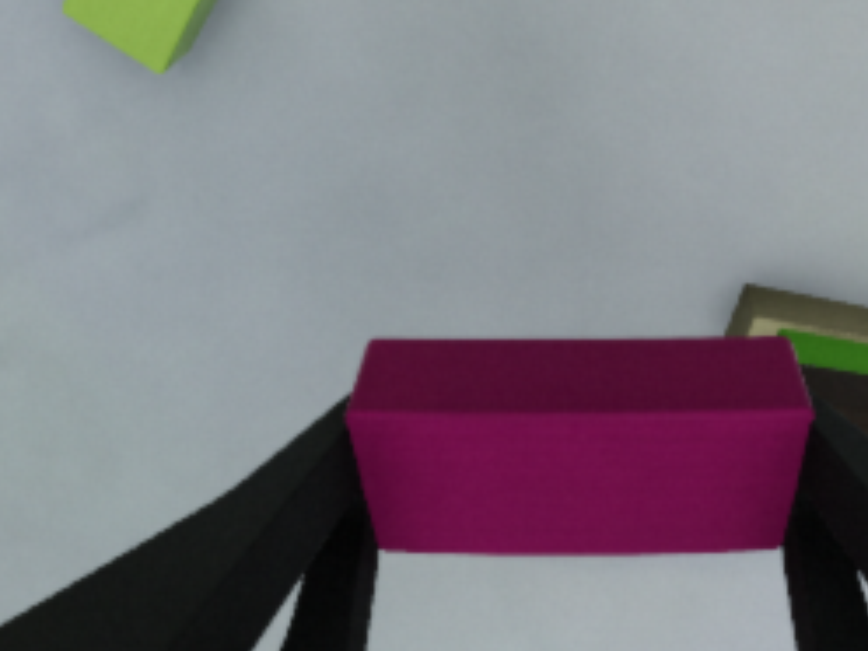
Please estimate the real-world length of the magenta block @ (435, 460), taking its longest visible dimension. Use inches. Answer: ~2.2 inches.
